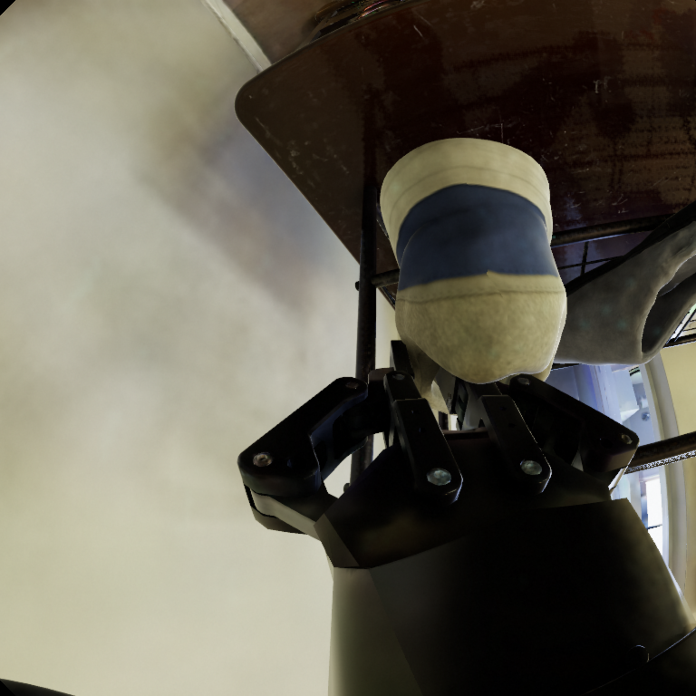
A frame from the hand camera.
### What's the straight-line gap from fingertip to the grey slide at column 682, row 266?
Around 10.1 in.

